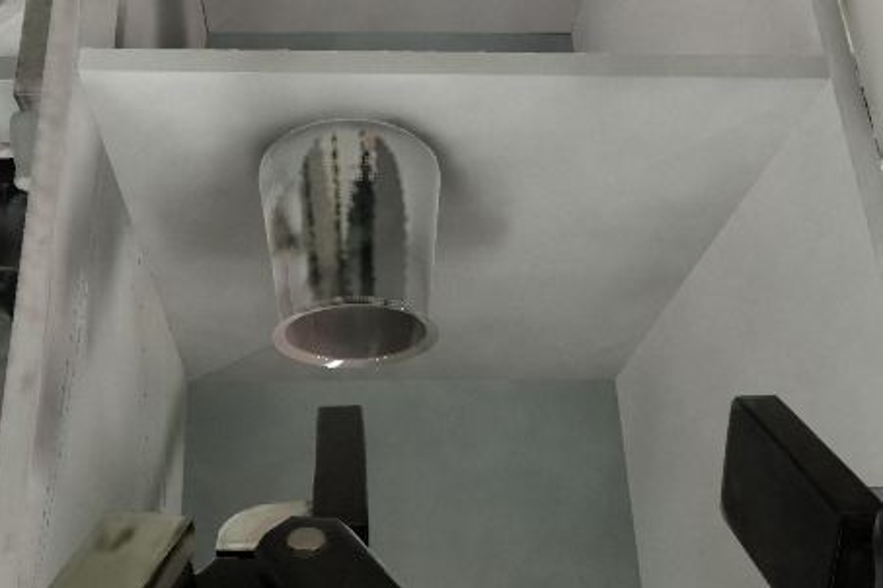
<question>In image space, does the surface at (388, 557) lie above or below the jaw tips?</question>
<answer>Below.</answer>
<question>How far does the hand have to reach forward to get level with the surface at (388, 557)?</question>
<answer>31.2 cm.</answer>
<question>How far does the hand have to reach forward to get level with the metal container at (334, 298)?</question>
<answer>15.1 cm.</answer>
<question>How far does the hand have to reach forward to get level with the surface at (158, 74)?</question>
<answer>17.4 cm.</answer>
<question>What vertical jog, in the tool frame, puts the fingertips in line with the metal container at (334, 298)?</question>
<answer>Down: 2.4 cm.</answer>
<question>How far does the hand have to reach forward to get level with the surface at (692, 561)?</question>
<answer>24.0 cm.</answer>
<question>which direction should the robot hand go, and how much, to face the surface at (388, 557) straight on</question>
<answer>Left: 1.3 cm, down: 22.0 cm.</answer>
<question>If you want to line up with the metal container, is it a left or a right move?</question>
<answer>Left.</answer>
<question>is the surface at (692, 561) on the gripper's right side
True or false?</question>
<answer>True.</answer>
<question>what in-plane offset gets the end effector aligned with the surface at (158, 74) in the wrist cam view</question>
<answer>Left: 9.0 cm, up: 4.1 cm.</answer>
